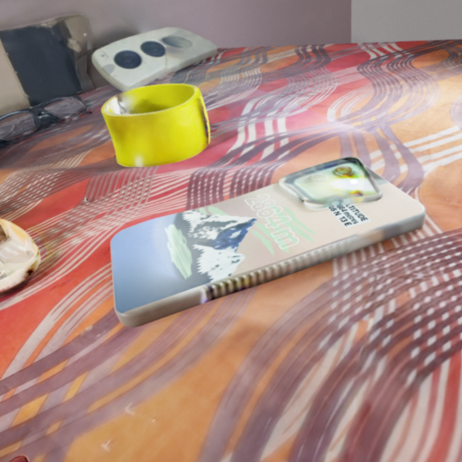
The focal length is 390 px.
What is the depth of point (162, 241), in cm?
22.2
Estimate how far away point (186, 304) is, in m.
0.18
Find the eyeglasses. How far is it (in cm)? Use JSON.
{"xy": [22, 118], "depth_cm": 49.8}
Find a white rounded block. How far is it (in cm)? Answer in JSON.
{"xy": [137, 60], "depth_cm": 63.2}
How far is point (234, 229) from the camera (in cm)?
21.8
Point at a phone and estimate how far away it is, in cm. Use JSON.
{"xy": [279, 247], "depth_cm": 20.1}
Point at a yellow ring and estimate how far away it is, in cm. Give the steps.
Position in the image: (155, 139)
Edge pixels: (110, 136), (207, 112)
Apparent size = √((207 - 110)² + (136 - 112)²) = 100 px
Physical size ≈ 8.9 cm
Depth = focal length · physical size / apparent size = 390 · 8.9 / 100 = 34.7 cm
